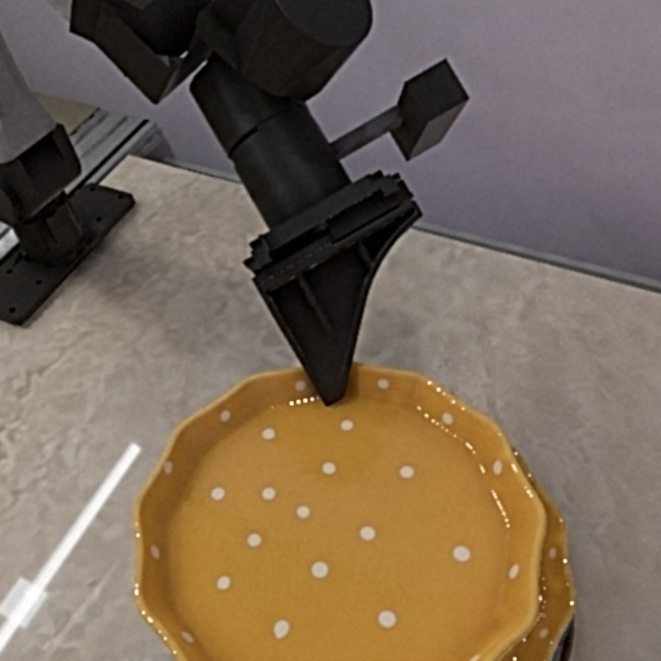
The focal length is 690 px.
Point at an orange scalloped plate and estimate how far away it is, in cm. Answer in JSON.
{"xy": [358, 536], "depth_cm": 33.8}
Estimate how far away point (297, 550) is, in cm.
33.7
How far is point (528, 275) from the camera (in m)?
0.645
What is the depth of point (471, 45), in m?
0.614
